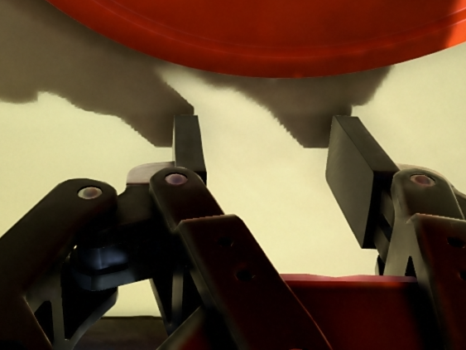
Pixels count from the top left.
1. Can you tell me how I should move the hand, sideways, vertically and forward or back, to get to the point at 17,151, in centimeters?
left: 7.6 cm, down: 0.7 cm, forward: 0.8 cm
2. Side of the point at 300,141 with respect to the end effector: left or right?
right
